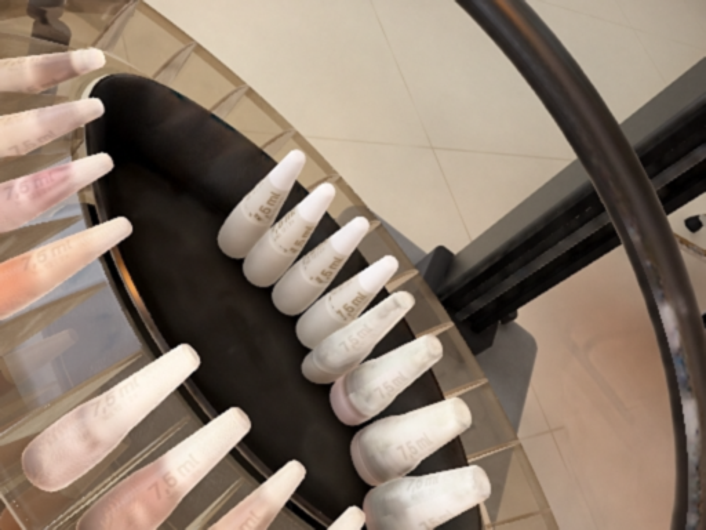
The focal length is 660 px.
**Question:** What's the range from the camera to the pale pink polish bottle at (21,191)? I need it in centimeters. Tell me briefly.
**Answer:** About 29.4 centimetres.

**Question:** What's the range from the camera to the white nail polish bottle at (266,271)? I need it in centimeters. Tell me briefly.
**Answer:** About 36.6 centimetres.

**Question:** What's the range from the camera to pixel (0,79)? I need it in centimeters. Tell me briefly.
**Answer:** About 32.3 centimetres.

**Question:** What's the range from the camera to pixel (19,149)? I need it in centimeters. Tell me briefly.
**Answer:** About 31.3 centimetres.

**Question:** What's the range from the camera to pixel (279,405)? I need it in centimeters. Tell me briefly.
**Answer:** About 35.4 centimetres.

**Question:** What's the range from the camera to pixel (459,427)? I need it in centimeters. Tell me briefly.
**Answer:** About 29.9 centimetres.

